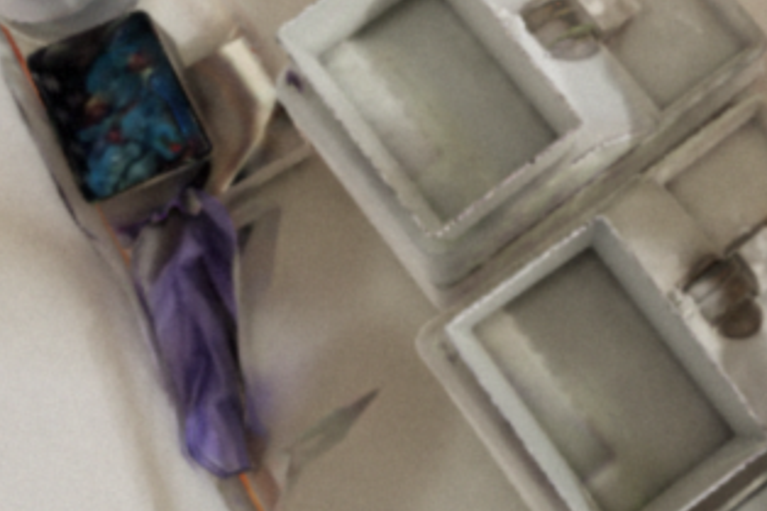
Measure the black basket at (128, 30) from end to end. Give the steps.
Real size ≈ 10.7 cm
Edges: (53, 134), (187, 77)
Size in pixels = √((187 − 53)² + (134 − 77)²) = 146 px
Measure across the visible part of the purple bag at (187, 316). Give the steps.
Real size ≈ 20.2 cm
Edges: (179, 193), (198, 464)
Size in pixels = √((198 − 179)² + (464 − 193)²) = 272 px
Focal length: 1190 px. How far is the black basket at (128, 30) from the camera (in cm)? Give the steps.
Distance from the camera = focal length × real size / size in pixels = 1190 × 10.7 / 146 = 87.2 cm
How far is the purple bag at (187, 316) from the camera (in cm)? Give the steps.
Distance from the camera = focal length × real size / size in pixels = 1190 × 20.2 / 272 = 88.4 cm
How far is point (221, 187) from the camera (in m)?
0.916
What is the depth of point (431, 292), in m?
0.832
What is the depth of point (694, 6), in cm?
85.4
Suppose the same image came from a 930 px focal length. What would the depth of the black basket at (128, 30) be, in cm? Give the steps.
Distance from the camera = focal length × real size / size in pixels = 930 × 10.7 / 146 = 68.2 cm
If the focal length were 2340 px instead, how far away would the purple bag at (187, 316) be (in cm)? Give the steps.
Distance from the camera = focal length × real size / size in pixels = 2340 × 20.2 / 272 = 173.8 cm
